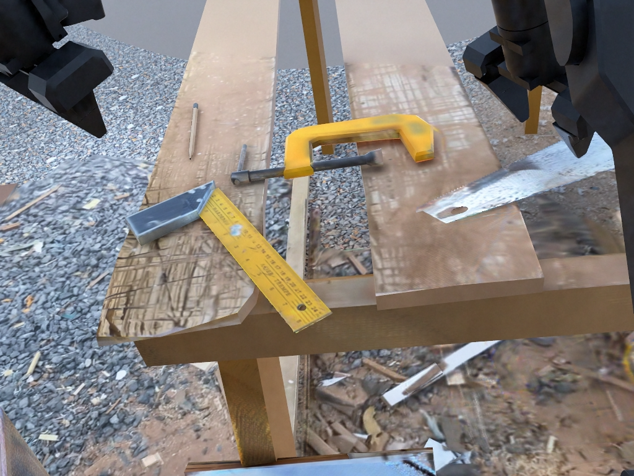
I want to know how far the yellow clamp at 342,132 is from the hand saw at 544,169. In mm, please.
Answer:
251 mm
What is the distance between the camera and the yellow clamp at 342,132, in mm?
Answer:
About 788 mm.
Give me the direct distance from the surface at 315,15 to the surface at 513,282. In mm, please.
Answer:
Around 1715 mm.
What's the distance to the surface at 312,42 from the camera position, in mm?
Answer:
2128 mm from the camera.
